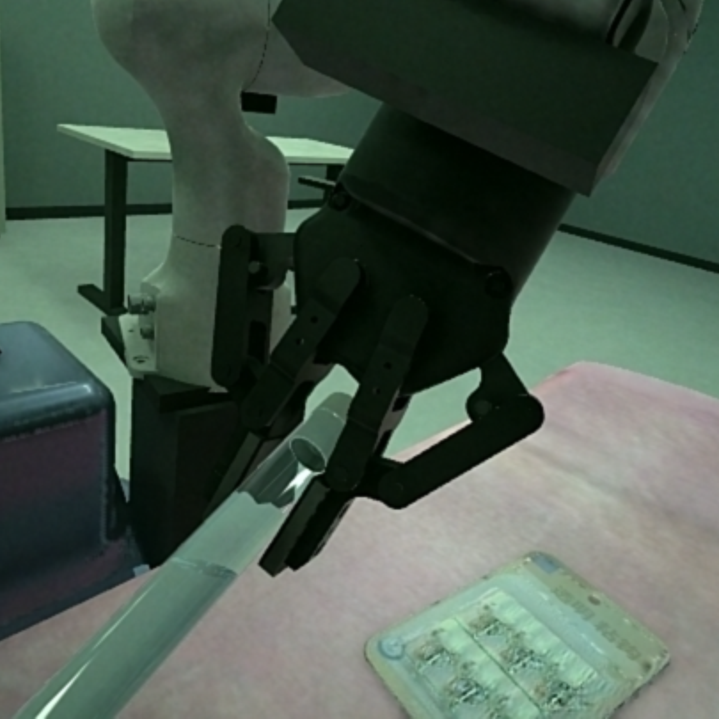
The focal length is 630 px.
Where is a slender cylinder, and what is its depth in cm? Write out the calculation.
Position in the image: (196, 563)
Endpoints: (166, 559), (214, 606)
Span in pixels = √((214 − 166)² + (606 − 559)²) = 67 px
Physical span ≈ 2.0 cm
Distance from the camera = focal length × physical span ÷ span in pixels = 630 × 2.0 ÷ 67 = 18.8 cm
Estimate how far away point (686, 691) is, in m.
0.364
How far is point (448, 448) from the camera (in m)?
0.199
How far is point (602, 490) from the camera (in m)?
0.552
